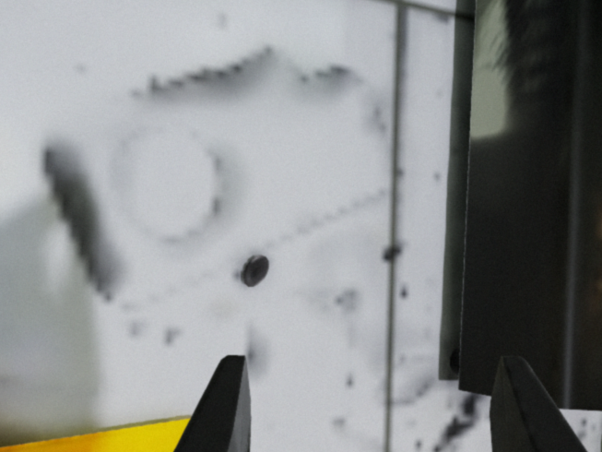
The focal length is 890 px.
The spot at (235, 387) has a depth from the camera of 11.8 centimetres.
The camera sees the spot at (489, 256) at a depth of 36.4 centimetres.
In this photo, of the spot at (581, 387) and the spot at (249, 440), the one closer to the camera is the spot at (249, 440).
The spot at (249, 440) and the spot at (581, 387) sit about 23.0 centimetres from each other.
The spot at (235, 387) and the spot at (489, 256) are 26.1 centimetres apart.
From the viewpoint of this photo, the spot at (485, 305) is 36.4 centimetres away.
